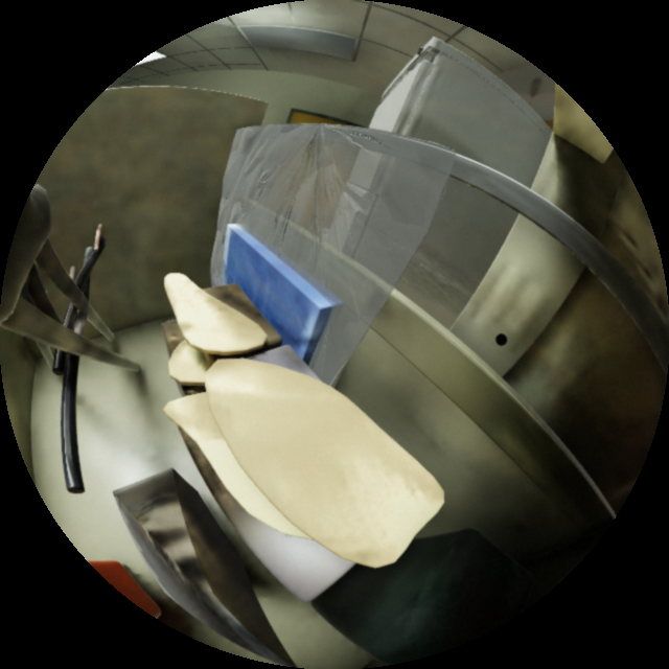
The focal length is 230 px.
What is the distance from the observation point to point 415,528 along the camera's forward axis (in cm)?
7.2

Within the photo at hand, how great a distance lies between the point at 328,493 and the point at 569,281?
0.142 meters

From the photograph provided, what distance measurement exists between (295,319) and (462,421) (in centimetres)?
11.8

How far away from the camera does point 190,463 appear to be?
0.155m

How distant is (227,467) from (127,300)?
0.865 feet

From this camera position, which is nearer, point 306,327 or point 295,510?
point 295,510

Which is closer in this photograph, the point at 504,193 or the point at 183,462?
the point at 504,193

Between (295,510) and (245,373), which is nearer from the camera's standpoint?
(295,510)

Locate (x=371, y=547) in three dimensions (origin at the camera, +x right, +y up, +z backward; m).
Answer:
(0.014, -0.083, -0.062)

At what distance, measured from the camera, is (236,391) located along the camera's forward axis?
0.323 feet

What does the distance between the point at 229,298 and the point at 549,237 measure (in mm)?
206

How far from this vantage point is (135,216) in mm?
159

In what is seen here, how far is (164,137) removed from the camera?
12.4 cm

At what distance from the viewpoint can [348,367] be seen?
0.527 feet

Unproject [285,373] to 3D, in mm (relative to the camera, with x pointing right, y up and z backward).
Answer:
(-25, -20, -118)

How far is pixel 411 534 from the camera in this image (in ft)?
0.227

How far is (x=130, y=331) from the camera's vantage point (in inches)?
8.84
